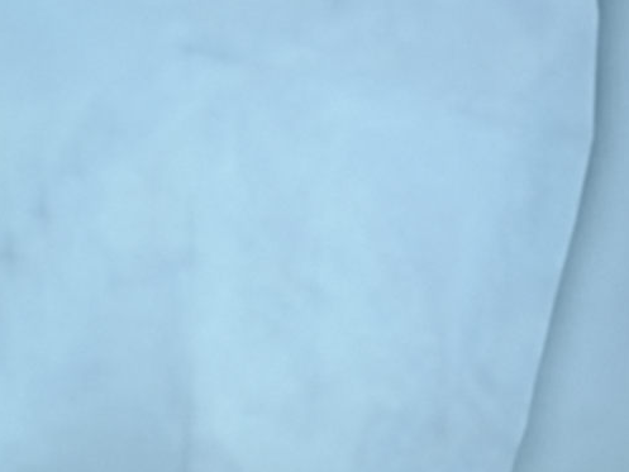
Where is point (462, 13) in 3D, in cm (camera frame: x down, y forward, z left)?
(-2.3, 16.5, -1.5)

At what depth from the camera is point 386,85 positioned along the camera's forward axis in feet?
0.541

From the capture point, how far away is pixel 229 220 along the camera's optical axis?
0.533 ft

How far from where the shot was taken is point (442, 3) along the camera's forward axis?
164mm

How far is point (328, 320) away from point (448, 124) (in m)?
0.024

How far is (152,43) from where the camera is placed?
15.7 centimetres

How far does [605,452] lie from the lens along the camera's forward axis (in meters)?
0.201

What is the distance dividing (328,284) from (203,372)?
0.054ft

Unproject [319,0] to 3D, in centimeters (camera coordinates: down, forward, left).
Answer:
(-2.4, 16.1, 0.0)

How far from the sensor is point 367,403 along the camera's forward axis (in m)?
0.165

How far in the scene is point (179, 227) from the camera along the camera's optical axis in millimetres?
162

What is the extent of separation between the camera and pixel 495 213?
16.7cm

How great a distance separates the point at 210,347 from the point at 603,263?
0.170ft

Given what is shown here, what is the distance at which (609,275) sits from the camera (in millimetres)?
191

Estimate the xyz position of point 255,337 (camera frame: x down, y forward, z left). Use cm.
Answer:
(1.1, 16.5, 0.6)
